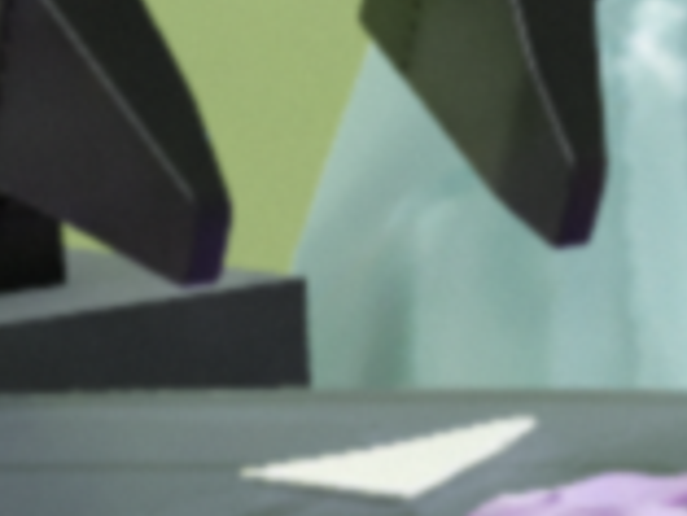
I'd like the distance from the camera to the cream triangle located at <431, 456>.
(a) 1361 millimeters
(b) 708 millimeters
(b)
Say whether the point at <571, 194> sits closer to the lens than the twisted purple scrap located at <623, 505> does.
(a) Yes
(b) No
(a)
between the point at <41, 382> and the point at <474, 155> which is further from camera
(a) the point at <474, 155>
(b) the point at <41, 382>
(b)
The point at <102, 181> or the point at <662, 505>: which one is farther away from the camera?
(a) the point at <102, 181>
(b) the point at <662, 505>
(b)
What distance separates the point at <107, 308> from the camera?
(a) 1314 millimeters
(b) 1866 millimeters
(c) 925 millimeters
(c)
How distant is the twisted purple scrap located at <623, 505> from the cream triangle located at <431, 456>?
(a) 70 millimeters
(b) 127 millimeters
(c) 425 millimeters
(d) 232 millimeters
(a)
